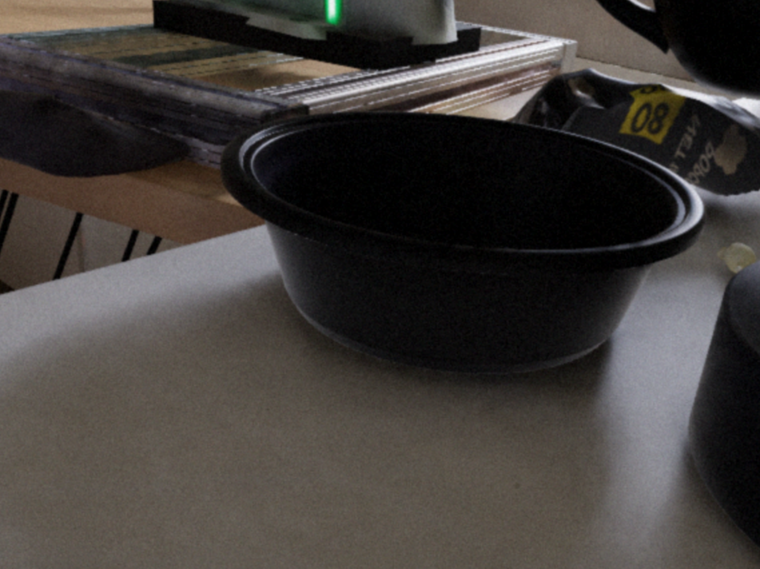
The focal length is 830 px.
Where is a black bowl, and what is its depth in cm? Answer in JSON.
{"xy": [442, 226], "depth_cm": 39.9}
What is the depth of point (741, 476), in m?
0.221
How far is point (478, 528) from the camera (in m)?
0.213
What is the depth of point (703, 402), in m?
0.249
